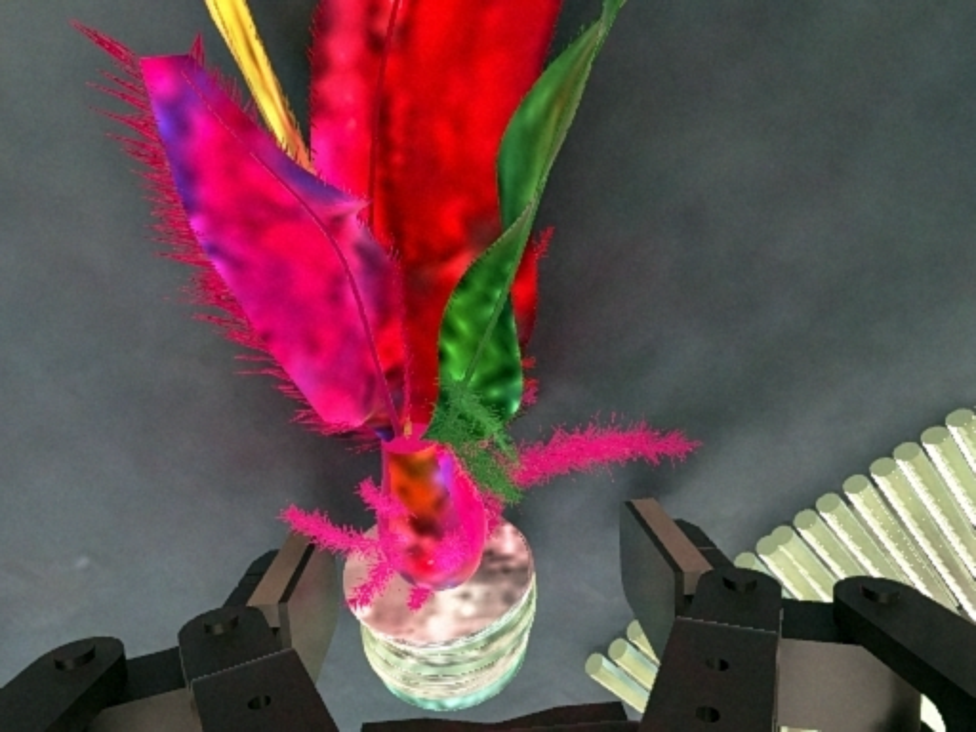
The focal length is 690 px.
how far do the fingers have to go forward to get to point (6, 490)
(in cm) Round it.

It's 1 centimetre.

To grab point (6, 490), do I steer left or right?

That's left.

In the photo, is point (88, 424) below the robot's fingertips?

No.

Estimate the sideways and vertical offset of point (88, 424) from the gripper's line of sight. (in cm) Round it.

Needs 8 centimetres left and 3 centimetres up to point at point (88, 424).

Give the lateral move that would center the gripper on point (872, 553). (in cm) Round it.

From here, 10 centimetres right.

